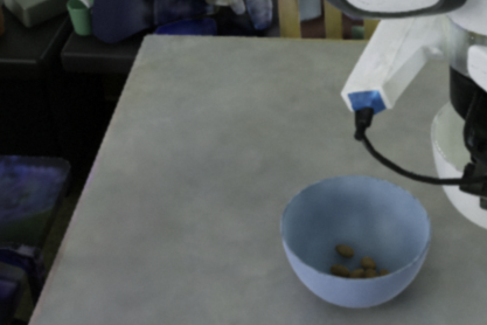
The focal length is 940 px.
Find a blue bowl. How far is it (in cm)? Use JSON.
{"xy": [401, 235], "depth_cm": 98.4}
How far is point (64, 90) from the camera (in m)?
2.146
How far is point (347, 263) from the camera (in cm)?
98.4
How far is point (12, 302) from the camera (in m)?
0.991
